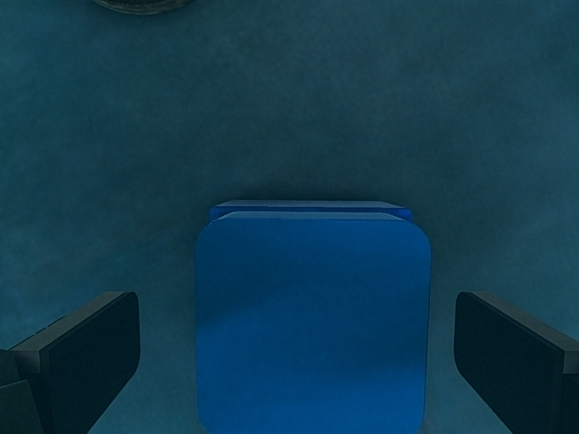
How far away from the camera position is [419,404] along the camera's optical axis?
9.8cm

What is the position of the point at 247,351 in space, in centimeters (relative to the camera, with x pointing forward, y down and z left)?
(9.8, 3.5, 1.1)

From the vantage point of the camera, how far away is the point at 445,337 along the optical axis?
6.19 inches

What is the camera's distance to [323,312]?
9.6 cm

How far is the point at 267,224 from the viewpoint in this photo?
3.72 inches

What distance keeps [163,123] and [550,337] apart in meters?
0.141

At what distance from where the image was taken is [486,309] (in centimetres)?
8.5

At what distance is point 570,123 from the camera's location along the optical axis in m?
0.147

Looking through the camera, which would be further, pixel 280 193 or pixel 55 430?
pixel 280 193

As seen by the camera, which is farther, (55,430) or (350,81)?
(350,81)

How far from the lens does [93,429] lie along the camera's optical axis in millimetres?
165

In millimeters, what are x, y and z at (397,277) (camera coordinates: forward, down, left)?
(95, 15, -27)

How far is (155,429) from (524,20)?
226 millimetres

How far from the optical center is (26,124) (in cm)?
15.2

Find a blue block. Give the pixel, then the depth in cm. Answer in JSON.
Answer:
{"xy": [302, 316], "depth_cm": 9.7}

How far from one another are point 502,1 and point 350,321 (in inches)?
5.35

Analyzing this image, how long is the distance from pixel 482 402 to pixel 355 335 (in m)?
0.102

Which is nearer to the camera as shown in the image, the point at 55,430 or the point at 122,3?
the point at 55,430
